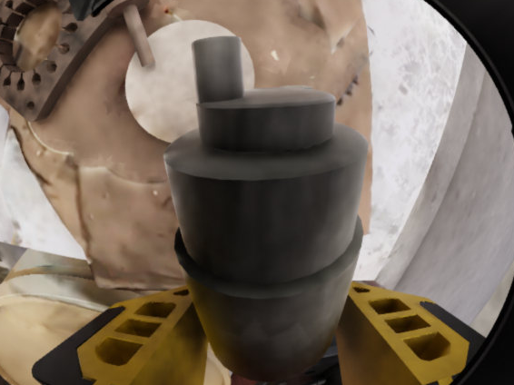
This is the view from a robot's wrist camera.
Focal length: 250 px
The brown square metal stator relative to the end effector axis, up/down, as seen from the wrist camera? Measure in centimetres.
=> 9.3 centimeters up
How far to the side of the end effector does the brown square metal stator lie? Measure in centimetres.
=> 10.6 centimeters to the left
